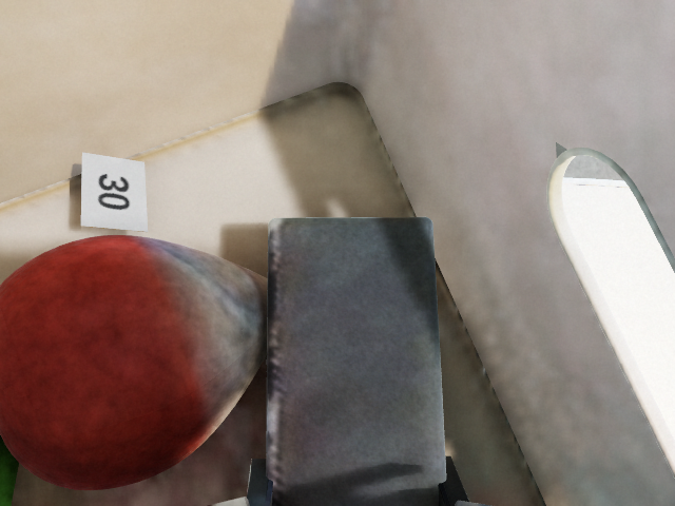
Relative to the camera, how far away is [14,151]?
191 mm

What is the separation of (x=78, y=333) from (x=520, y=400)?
137 millimetres

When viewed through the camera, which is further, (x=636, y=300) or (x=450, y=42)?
(x=636, y=300)

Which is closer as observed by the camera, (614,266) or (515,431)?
(515,431)

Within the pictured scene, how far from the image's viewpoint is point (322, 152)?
23.1 centimetres

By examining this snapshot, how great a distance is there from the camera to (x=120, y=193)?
7.22 inches

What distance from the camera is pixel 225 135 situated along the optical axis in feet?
0.75

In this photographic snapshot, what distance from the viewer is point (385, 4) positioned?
6.99 inches

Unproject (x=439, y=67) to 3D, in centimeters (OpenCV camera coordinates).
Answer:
(2.8, -5.1, 16.0)

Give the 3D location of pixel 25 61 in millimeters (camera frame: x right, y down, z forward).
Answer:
(-84, -52, 157)

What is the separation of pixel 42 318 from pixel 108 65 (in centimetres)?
7.7

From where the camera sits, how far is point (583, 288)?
5.20 inches

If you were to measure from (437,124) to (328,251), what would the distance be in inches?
1.97

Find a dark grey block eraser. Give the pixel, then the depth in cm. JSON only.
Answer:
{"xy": [374, 324], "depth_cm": 16.8}

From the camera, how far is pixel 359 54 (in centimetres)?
21.0

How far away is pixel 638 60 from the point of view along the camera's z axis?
0.09m

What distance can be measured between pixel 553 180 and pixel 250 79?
0.12 meters

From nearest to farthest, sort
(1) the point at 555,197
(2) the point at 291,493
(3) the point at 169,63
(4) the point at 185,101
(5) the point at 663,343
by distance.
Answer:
(1) the point at 555,197 < (2) the point at 291,493 < (3) the point at 169,63 < (4) the point at 185,101 < (5) the point at 663,343
